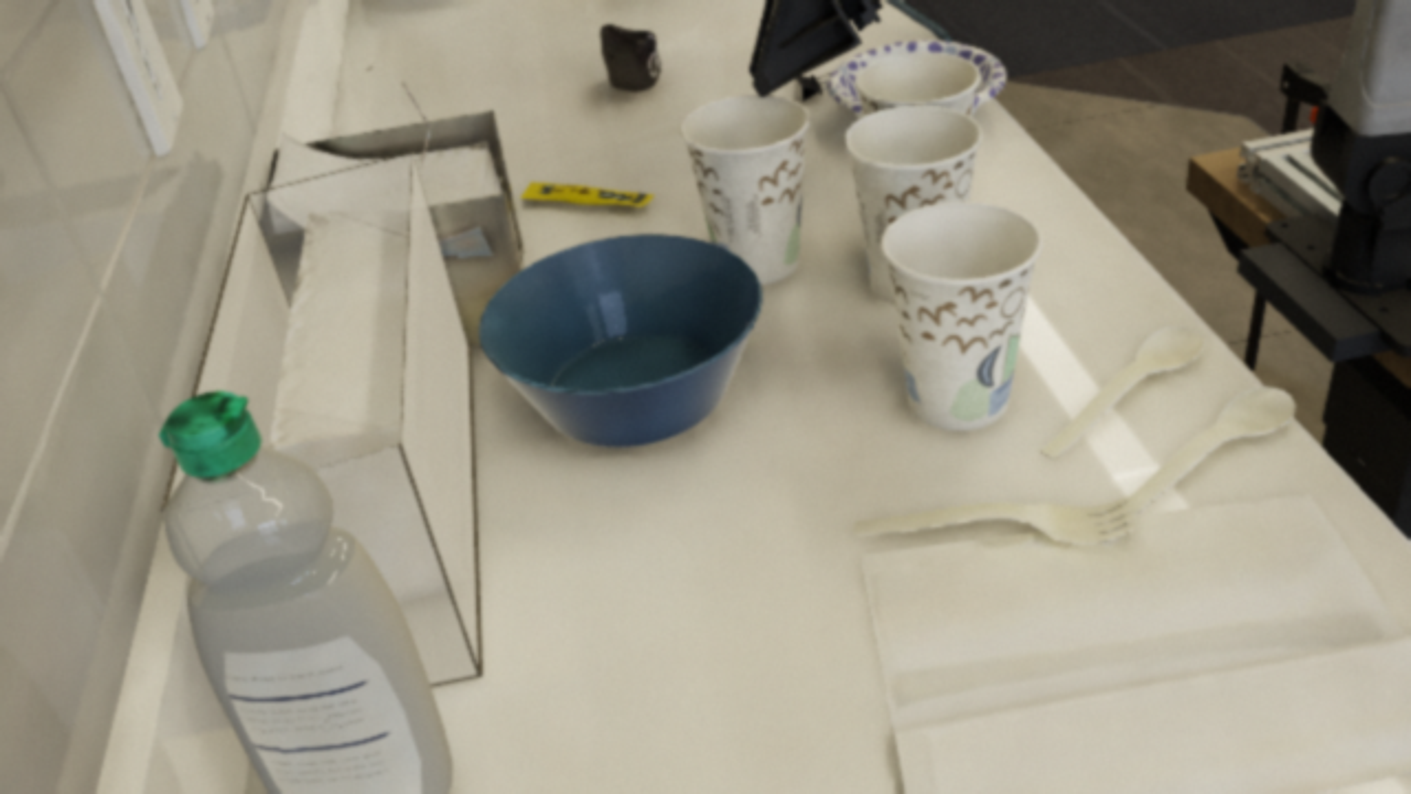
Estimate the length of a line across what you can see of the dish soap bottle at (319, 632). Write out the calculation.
Physical size ≈ 8.1 cm
Opposite edges: (207, 675), (398, 602)
Size in pixels = √((398 - 207)² + (675 - 602)²) = 204 px
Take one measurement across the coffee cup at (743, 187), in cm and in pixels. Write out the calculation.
Physical size ≈ 7.3 cm
Opposite edges: (697, 183), (802, 192)
Size in pixels = √((802 - 697)² + (192 - 183)²) = 105 px
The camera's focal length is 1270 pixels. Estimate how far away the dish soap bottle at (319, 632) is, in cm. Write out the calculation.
Depth = focal length · physical size / size in pixels = 1270 · 8.1 / 204 = 50.4 cm
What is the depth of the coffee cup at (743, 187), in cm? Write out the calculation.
Depth = focal length · physical size / size in pixels = 1270 · 7.3 / 105 = 88.3 cm
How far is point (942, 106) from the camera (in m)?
0.87
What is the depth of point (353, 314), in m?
0.71
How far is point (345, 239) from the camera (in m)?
0.78
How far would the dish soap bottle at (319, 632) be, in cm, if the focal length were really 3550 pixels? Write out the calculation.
Depth = focal length · physical size / size in pixels = 3550 · 8.1 / 204 = 141.0 cm
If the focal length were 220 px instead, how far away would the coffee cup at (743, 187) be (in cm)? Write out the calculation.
Depth = focal length · physical size / size in pixels = 220 · 7.3 / 105 = 15.3 cm
